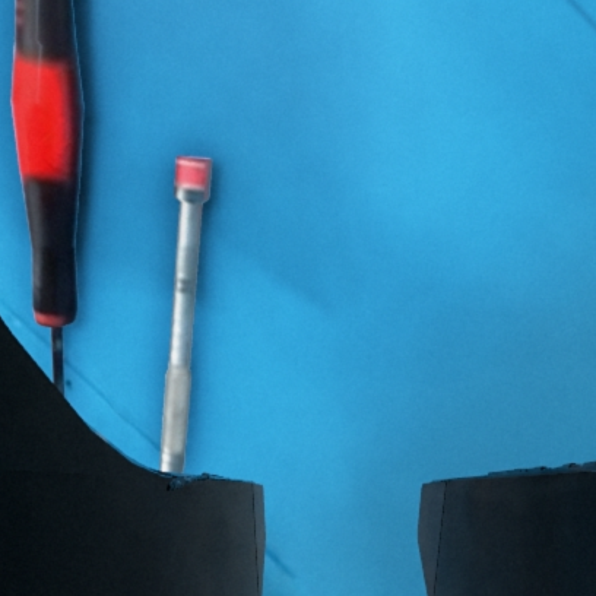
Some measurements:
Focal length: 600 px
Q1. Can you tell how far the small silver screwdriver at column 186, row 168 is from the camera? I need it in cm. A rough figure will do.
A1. ~15 centimeters

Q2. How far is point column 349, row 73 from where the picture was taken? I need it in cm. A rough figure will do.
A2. ~15 centimeters

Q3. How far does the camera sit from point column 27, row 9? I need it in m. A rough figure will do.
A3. ~0.14 meters

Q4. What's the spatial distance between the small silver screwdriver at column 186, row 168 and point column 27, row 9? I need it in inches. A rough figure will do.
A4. ~2 inches

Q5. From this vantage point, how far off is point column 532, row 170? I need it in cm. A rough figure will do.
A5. ~15 centimeters

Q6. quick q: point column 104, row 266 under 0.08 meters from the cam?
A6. nope

